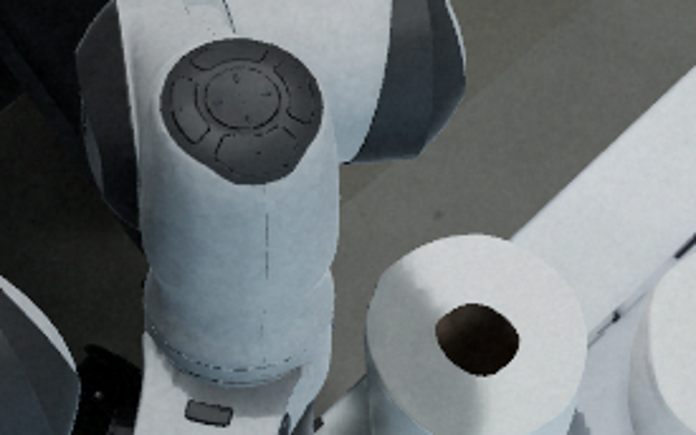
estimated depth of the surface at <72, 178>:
7.5 ft
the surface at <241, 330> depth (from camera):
3.4 ft
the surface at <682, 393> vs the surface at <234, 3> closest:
the surface at <234, 3>
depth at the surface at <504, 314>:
4.2 ft
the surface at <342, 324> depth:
7.2 ft
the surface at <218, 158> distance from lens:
3.1 ft
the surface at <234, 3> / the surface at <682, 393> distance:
1.2 ft
